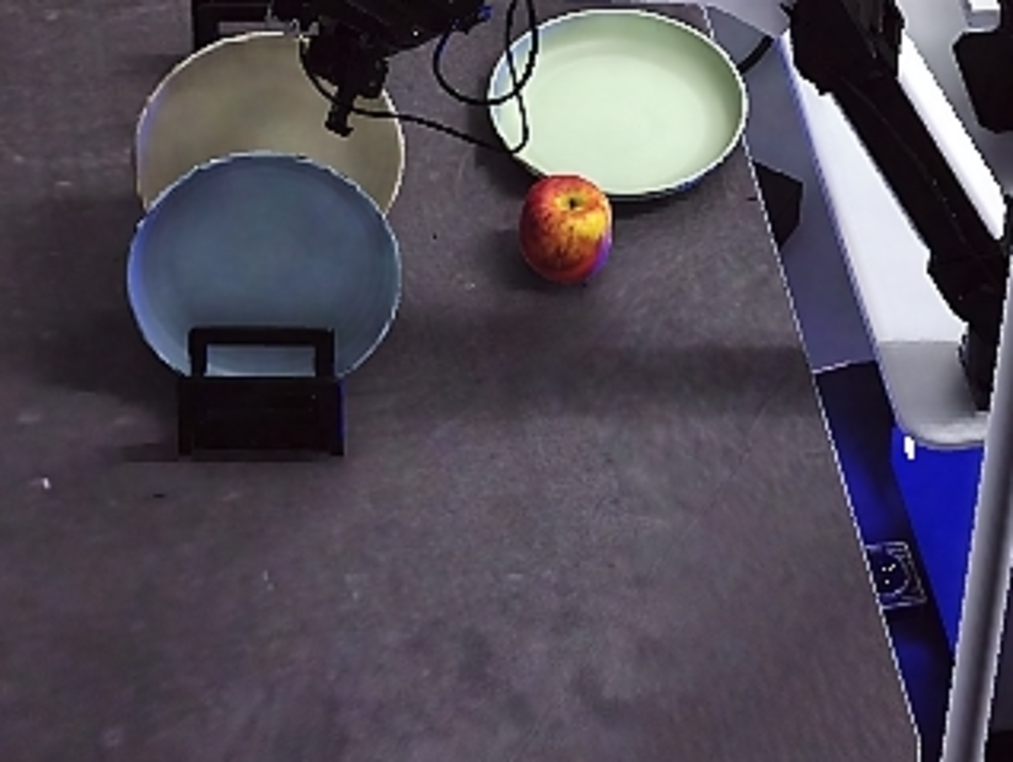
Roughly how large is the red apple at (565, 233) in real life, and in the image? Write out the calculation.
True size ≈ 7.9 cm
Opposite edges: (565, 176), (565, 283)
Size in the image = 283 - 176 = 107 px
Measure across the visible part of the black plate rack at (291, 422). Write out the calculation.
True size ≈ 11.9 cm
Opposite edges: (175, 390), (344, 390)
Size in the image = 344 - 175 = 169 px
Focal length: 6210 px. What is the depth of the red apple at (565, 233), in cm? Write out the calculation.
Distance from the camera = focal length · true size / size in the image = 6210 · 7.9 / 107 = 458.5 cm
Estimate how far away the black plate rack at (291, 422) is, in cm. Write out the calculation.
Distance from the camera = focal length · true size / size in the image = 6210 · 11.9 / 169 = 437.3 cm
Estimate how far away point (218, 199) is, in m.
4.436
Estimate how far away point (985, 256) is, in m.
4.406
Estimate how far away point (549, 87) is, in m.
4.722
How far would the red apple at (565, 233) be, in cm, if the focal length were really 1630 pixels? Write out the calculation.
Distance from the camera = focal length · true size / size in the image = 1630 · 7.9 / 107 = 120.3 cm
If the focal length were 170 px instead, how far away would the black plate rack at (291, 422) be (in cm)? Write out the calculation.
Distance from the camera = focal length · true size / size in the image = 170 · 11.9 / 169 = 12.0 cm
